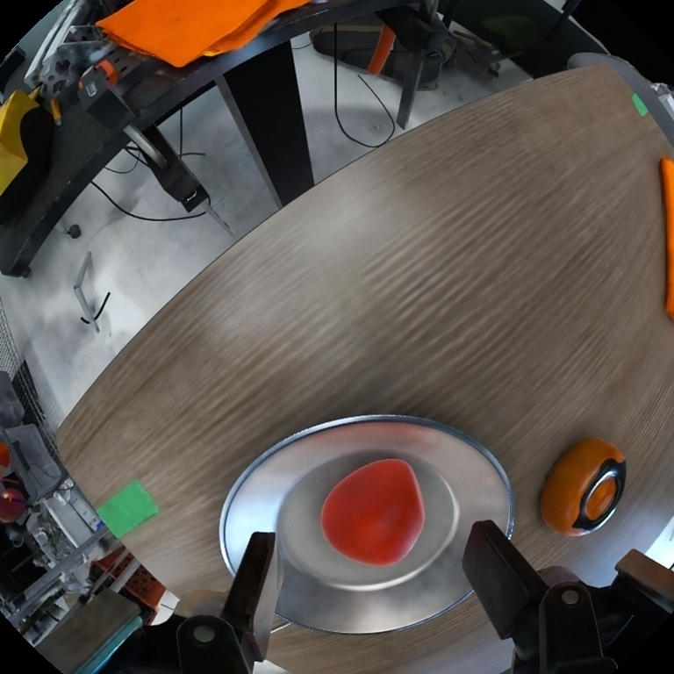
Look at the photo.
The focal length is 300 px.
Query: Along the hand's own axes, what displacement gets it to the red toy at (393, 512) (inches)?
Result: 0.3 right, 0.3 up, 0.4 forward
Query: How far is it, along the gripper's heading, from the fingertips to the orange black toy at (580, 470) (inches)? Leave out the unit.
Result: 1.0
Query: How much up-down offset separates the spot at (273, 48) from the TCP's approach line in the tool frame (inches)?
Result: 14.0 up
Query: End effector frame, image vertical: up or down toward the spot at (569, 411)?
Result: up
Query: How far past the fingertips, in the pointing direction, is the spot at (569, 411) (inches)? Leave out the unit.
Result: 1.9
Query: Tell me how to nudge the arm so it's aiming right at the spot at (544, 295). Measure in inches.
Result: 3.7 right, 3.5 up
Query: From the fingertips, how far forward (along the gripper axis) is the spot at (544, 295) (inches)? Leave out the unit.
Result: 1.9
